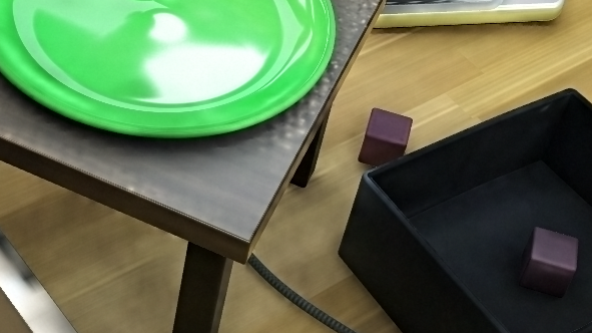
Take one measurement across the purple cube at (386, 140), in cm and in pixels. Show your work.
True span ≈ 2.6 cm
Opposite edges: (364, 134), (406, 146)
Span in pixels = √((406 - 364)² + (146 - 134)²) = 44 px
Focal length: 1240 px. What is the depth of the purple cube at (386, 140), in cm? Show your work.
Distance from the camera = focal length × true span / span in pixels = 1240 × 2.6 / 44 = 73.3 cm
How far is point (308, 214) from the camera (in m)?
0.726
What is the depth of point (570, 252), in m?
0.686
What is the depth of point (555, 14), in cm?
87.3
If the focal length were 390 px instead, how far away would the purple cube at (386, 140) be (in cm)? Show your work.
Distance from the camera = focal length × true span / span in pixels = 390 × 2.6 / 44 = 23.0 cm
